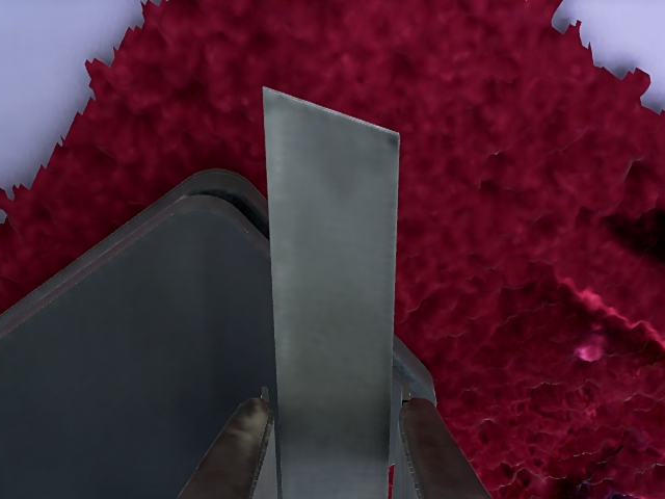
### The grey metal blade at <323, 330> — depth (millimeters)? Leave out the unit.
123

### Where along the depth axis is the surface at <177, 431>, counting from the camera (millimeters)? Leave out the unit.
188

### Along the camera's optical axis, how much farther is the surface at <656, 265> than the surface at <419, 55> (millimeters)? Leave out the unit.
25

